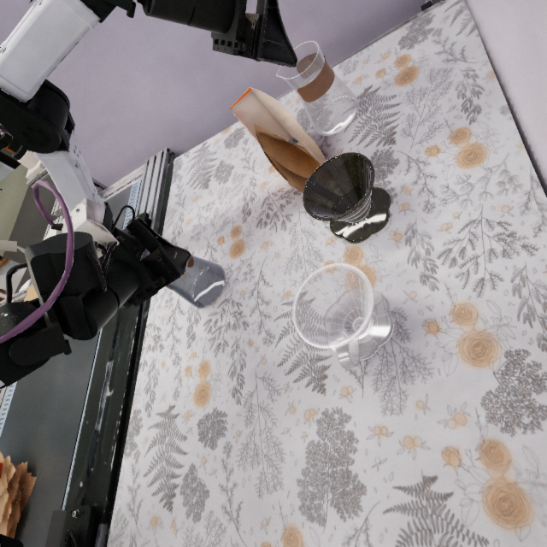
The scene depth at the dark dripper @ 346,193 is 581 mm.
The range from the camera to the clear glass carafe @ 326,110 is 657 mm.
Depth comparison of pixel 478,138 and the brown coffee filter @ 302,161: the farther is the brown coffee filter @ 302,161.
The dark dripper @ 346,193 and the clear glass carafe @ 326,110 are 173 mm apart.
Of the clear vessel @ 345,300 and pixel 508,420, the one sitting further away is the clear vessel @ 345,300.
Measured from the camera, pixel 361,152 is 644 mm away.
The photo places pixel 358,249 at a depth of 572 mm.
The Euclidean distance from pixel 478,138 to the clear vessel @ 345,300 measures 286 mm.
